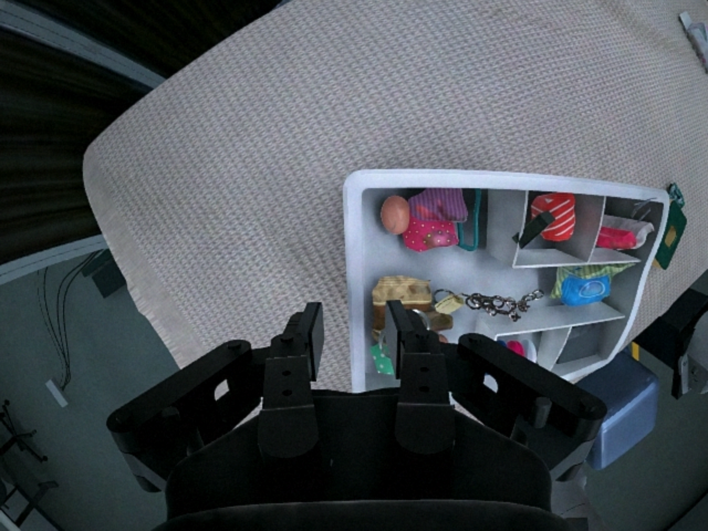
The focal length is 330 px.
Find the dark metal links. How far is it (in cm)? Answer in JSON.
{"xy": [481, 299], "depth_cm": 16.5}
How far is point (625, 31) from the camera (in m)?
0.302
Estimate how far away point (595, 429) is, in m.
0.059
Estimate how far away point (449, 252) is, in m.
0.201
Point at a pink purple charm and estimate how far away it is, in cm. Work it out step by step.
Position in the image: (428, 212)
Edges: (381, 219), (477, 219)
Span in the image = 477 - 381 = 96 px
Physical span ≈ 5.6 cm
Distance = focal length × physical span / span in the image = 330 × 5.6 / 96 = 19.2 cm
